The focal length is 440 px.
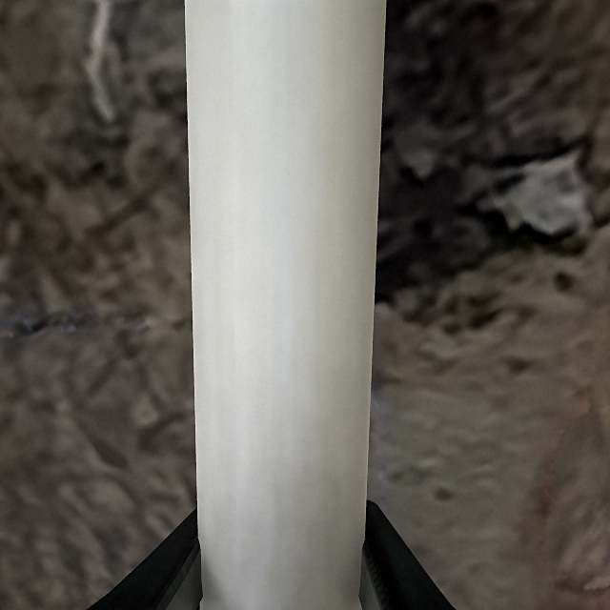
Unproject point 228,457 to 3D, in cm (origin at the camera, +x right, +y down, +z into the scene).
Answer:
(-1.1, 2.2, 6.3)

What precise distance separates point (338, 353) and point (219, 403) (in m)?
0.018

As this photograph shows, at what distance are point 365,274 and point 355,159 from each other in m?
0.016

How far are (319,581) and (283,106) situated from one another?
6.7cm

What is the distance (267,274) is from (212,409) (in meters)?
0.022

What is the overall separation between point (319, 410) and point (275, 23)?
0.049 m

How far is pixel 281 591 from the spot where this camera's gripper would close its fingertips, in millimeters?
29

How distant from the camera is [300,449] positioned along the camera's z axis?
61mm

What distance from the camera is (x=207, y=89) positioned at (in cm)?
5.7

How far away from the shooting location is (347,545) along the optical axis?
0.222 ft

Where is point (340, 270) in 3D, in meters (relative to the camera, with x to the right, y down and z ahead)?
(0.005, -0.005, 0.059)

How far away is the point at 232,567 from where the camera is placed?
0.214 feet

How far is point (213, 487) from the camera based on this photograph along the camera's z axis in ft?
0.215

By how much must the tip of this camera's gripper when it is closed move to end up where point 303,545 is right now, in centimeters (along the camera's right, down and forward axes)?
(0.4, -1.2, -3.0)

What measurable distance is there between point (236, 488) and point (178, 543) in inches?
0.79

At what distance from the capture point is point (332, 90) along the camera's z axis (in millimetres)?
55

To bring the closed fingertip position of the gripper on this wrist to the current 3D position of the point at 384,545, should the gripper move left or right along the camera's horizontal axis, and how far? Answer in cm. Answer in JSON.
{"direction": "right", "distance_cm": 1.7}

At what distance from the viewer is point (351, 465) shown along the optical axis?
0.216 ft

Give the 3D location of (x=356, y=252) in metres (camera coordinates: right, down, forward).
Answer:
(0.007, -0.007, 0.061)

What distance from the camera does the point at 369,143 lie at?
0.060 metres

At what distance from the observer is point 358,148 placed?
5.8 cm
